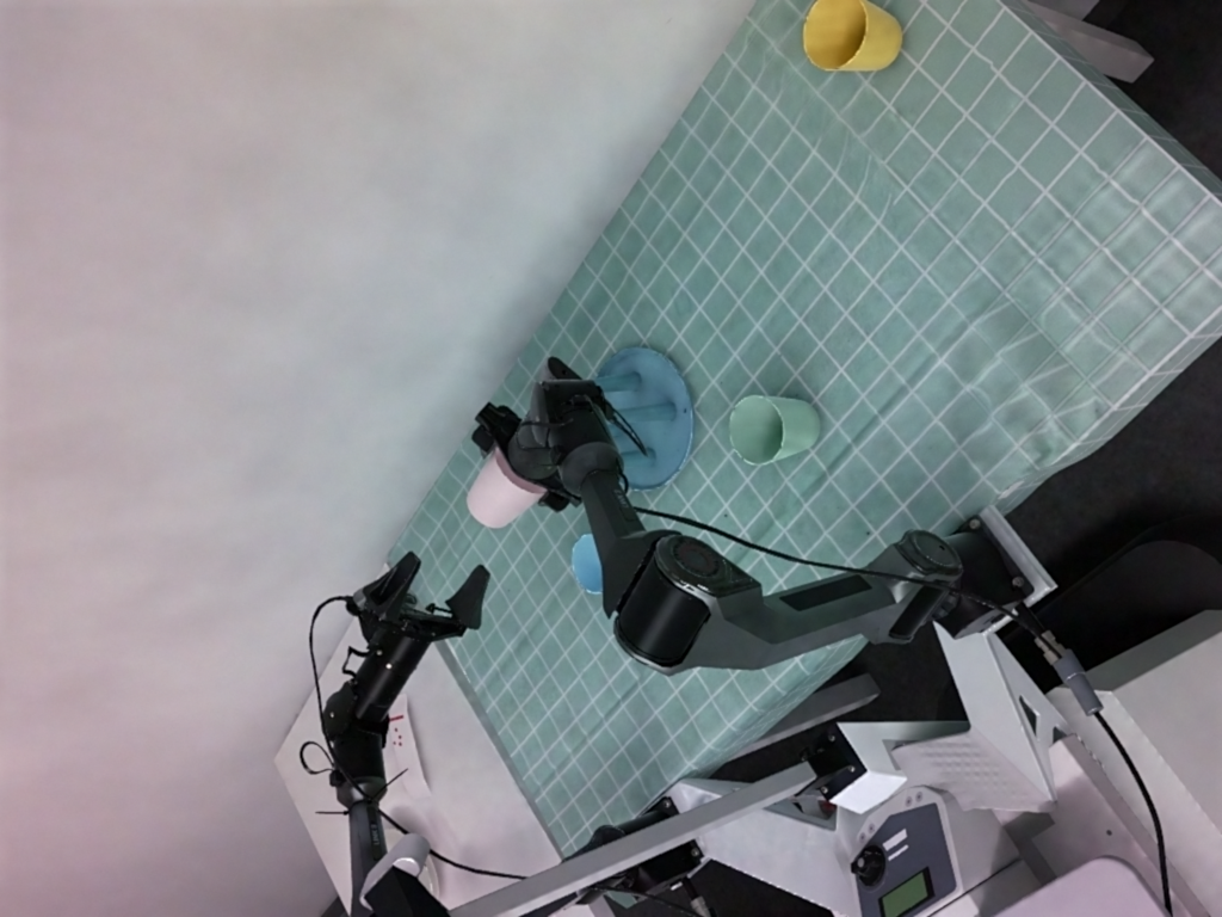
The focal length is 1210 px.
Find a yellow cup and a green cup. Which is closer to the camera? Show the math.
Yellow cup: at (837, 47), depth ≈ 125.3 cm
Green cup: at (772, 426), depth ≈ 137.8 cm
Depths: 125.3 < 137.8
Closer to the camera: yellow cup
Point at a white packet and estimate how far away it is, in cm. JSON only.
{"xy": [403, 732], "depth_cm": 198.1}
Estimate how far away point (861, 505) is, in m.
1.32
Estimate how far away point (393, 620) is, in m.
1.33
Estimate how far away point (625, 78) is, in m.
1.35
